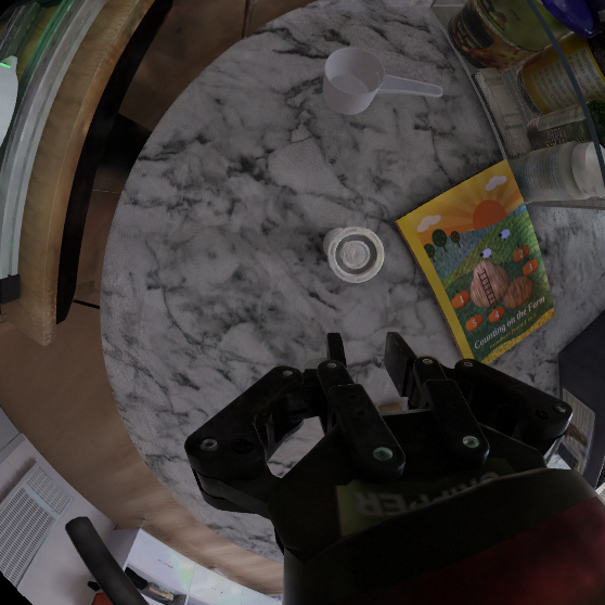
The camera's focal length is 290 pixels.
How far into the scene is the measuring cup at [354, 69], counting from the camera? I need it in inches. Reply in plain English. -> The z-distance from the camera to the measuring cup at [354, 69] is 7.7 in.
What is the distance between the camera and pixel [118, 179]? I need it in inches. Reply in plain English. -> The distance between the lens and pixel [118, 179] is 16.4 in.
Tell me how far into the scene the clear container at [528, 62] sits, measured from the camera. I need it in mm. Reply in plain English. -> The camera is separated from the clear container at [528, 62] by 120 mm.
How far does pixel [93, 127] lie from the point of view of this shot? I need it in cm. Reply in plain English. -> The distance between the lens and pixel [93, 127] is 27.7 cm.
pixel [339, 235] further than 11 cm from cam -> yes
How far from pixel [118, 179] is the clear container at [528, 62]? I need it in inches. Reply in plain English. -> The distance of the clear container at [528, 62] from pixel [118, 179] is about 23.0 in.
